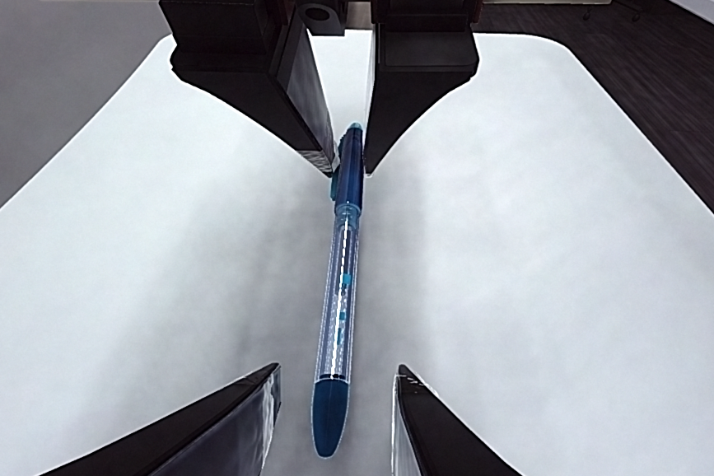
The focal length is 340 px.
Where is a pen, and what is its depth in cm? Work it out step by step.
Position in the image: (340, 330)
Edge pixels: (325, 458), (348, 203)
Apparent span = √((348 − 325)² + (458 − 203)²) = 256 px
Real span ≈ 8.6 cm
Depth = focal length × real span ÷ apparent span = 340 × 8.6 ÷ 256 = 11.4 cm
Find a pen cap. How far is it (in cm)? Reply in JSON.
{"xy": [343, 181], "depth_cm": 15.0}
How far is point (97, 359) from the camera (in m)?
0.144
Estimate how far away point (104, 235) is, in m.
0.189
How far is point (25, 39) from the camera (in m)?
0.512
